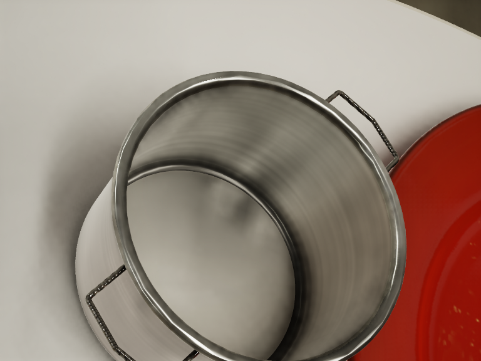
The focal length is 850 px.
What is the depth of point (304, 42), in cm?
37.9
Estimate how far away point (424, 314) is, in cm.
34.1
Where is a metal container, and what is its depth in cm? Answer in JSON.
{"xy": [225, 222], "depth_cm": 32.6}
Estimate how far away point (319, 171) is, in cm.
30.4
